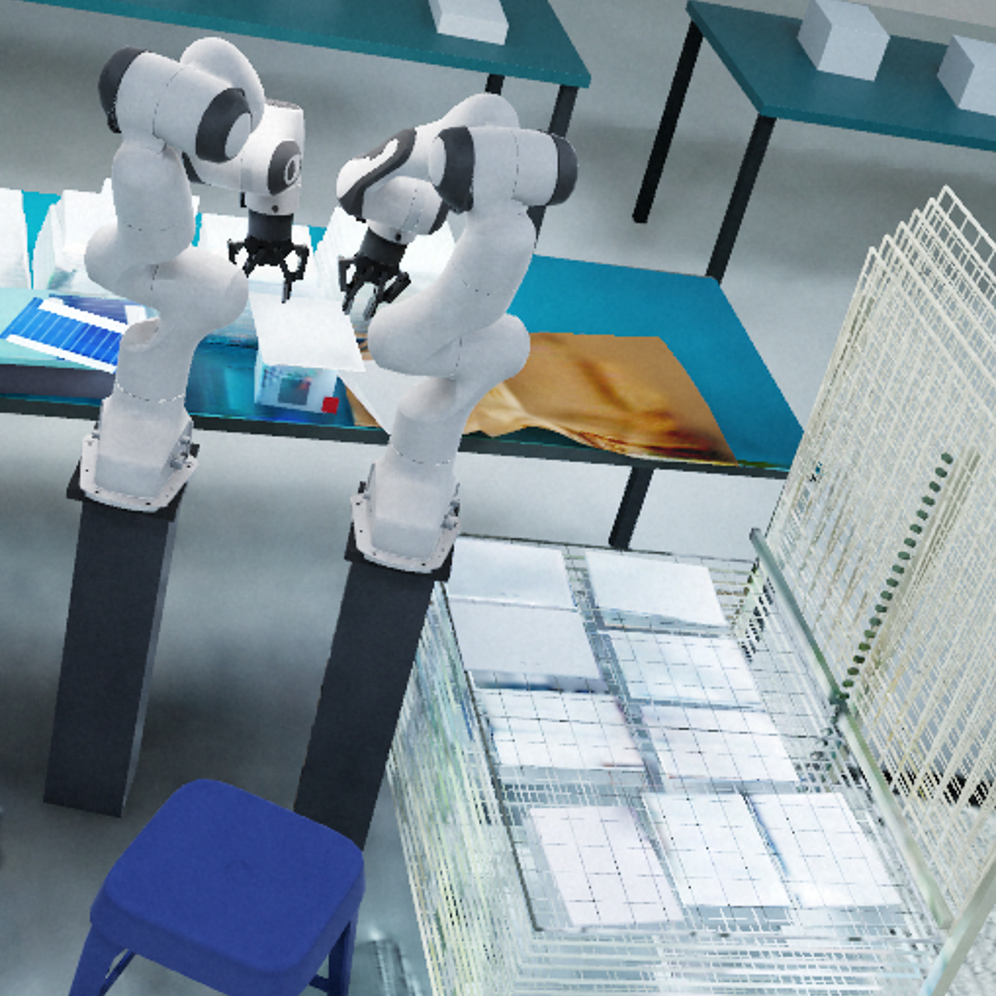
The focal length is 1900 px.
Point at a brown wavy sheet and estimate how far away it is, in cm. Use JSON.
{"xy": [617, 386], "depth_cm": 367.3}
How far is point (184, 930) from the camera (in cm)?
269.0
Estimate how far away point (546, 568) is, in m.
3.407
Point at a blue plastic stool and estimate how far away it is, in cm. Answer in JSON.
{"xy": [226, 860], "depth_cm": 282.3}
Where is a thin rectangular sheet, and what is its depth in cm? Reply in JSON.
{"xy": [308, 325], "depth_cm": 329.8}
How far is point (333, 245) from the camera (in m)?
3.620
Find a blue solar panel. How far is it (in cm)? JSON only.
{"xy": [90, 331], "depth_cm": 319.1}
